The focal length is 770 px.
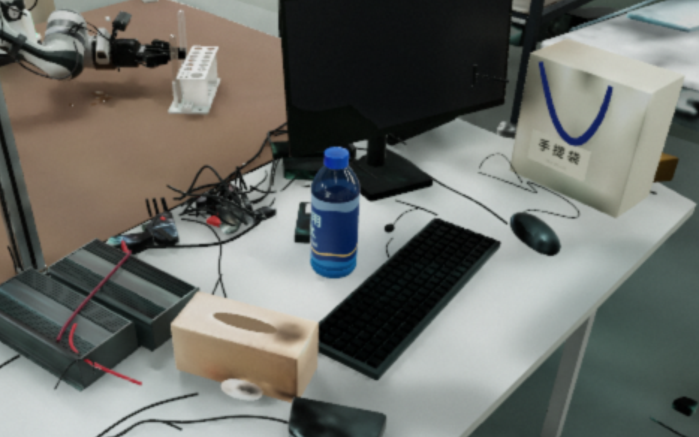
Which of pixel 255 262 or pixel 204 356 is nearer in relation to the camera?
pixel 204 356

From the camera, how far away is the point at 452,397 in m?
1.160

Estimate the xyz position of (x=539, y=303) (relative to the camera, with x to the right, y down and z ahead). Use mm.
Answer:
(334, 149, 1360)

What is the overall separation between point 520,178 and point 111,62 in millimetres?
1088

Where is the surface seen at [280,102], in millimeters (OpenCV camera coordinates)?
(-181, -303, 2023)

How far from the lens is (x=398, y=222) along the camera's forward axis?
1.564 m

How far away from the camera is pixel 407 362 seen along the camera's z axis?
1219mm

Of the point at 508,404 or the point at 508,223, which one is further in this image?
the point at 508,404

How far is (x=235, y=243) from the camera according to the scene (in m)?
1.480

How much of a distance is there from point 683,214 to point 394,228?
0.613 metres

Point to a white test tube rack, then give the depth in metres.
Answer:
(196, 99), 1.967 metres

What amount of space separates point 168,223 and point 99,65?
2.334 feet

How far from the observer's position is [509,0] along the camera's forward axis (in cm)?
159.7

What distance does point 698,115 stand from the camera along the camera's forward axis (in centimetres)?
237.6

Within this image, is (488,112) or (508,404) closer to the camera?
(508,404)

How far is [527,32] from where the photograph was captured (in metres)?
2.523

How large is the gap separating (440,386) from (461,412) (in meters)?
0.057

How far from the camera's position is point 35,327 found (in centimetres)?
116.7
